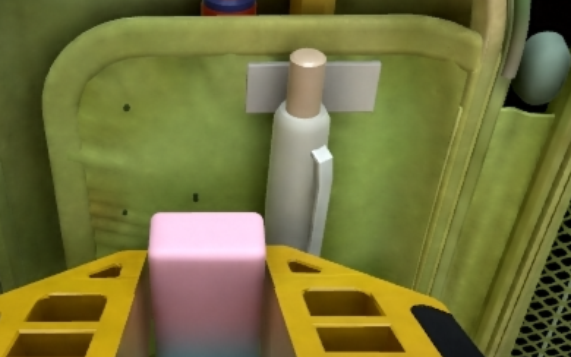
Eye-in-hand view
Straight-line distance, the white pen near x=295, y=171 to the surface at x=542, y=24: 0.059 meters.
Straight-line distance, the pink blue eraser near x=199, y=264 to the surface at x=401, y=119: 0.052 meters.
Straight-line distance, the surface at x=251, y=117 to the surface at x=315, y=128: 0.015 meters.
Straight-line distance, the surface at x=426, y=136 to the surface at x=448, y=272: 0.033 meters.
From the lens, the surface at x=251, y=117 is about 0.149 meters away.
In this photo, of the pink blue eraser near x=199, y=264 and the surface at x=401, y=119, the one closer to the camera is the pink blue eraser near x=199, y=264.
